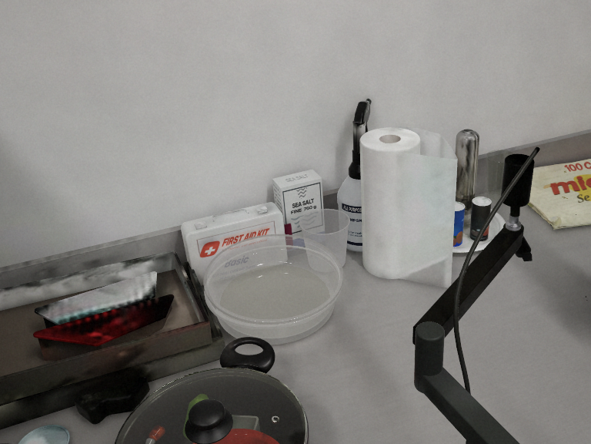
How long would a straight line from the paper towel roll seen at column 422, row 171 to the clear plastic bowl seen at column 273, row 276 be?
(1) 0.65 m
(2) 0.37 m
(3) 1.16 m
-> (2)
What's the distance from my viewpoint to the paper towel roll seen at column 422, row 171?
(1) 2.95 m
(2) 1.82 m
(3) 1.12 m
-> (3)
Please tell me the depth of pixel column 255, row 32 as seen from the camera.
(1) 1.19 m
(2) 3.43 m
(3) 2.41 m
(4) 1.69 m
-> (1)
Tell me which of pixel column 168, row 327 and pixel column 447, row 68 sits nearer to the lens.
(1) pixel column 168, row 327
(2) pixel column 447, row 68
-> (1)
